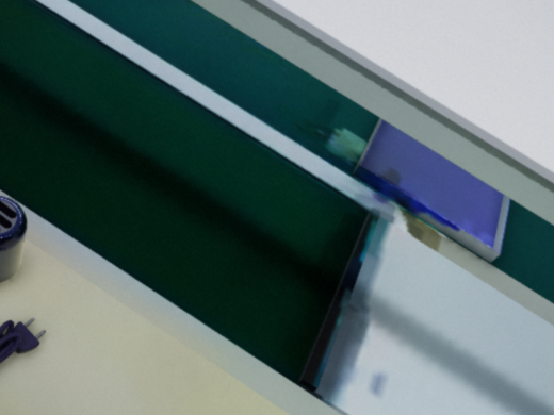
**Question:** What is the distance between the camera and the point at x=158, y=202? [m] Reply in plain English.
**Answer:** The camera is 1.050 meters from the point at x=158, y=202.

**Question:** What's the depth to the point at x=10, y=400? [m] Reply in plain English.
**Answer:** Depth: 0.782 meters.

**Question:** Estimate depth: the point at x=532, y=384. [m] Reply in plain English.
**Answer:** Approximately 1.123 meters.

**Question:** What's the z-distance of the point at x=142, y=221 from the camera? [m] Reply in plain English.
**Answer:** Maybe 1.016 meters.

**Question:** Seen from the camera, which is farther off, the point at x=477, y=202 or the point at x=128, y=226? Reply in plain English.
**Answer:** The more distant is the point at x=477, y=202.

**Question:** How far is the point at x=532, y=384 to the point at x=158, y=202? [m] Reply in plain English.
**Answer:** About 0.615 meters.

